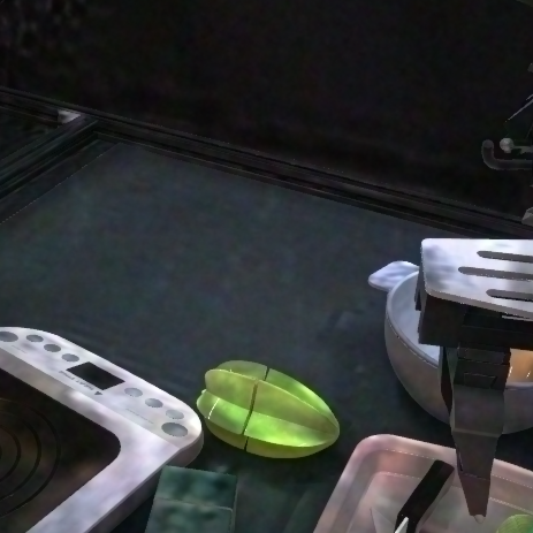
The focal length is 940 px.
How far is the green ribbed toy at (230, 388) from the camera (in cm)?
51.2
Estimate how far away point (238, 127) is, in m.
0.835
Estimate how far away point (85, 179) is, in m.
0.799
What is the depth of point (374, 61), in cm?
75.2
